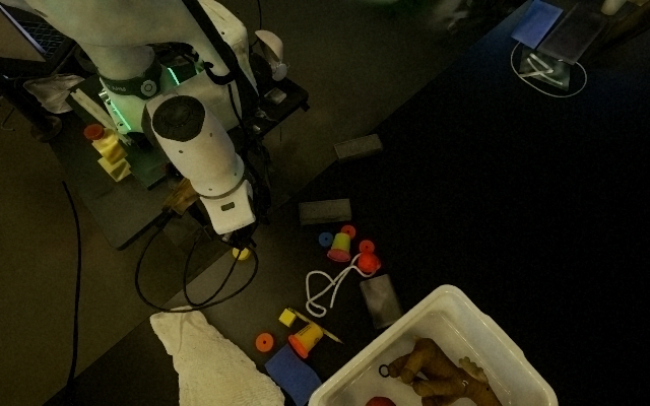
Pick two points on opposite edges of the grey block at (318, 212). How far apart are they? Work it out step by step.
True size ~ 12.5 cm
Opposite edges: (299, 214), (351, 209)
Size in the image = sqrt((351 - 299)**2 + (214 - 209)**2) = 52 px
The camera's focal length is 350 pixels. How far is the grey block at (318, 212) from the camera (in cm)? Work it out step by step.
Depth = focal length * true size / size in the image = 350 * 12.5 / 52 = 84.1 cm
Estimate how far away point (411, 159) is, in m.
0.942
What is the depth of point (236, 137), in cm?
84.3
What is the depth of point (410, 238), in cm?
83.4
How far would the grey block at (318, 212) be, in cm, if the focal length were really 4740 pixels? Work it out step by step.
Depth = focal length * true size / size in the image = 4740 * 12.5 / 52 = 1139.4 cm
